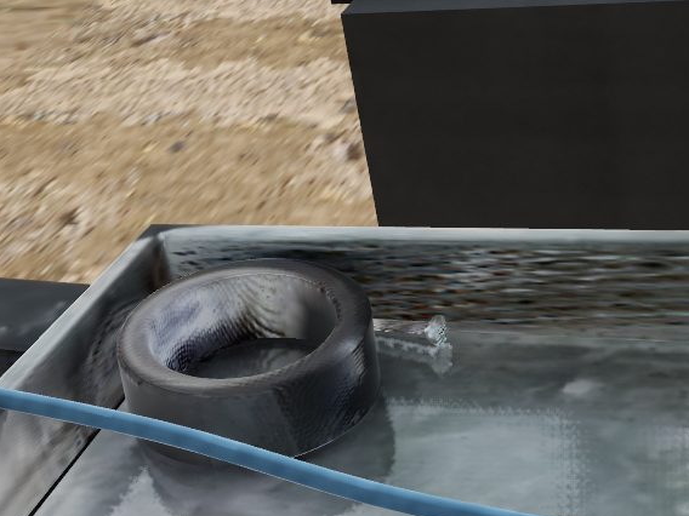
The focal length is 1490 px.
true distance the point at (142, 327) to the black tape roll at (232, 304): 2.7 cm.
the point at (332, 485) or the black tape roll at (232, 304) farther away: The black tape roll at (232, 304).
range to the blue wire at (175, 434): 29.0 cm.
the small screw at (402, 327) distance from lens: 35.2 cm.
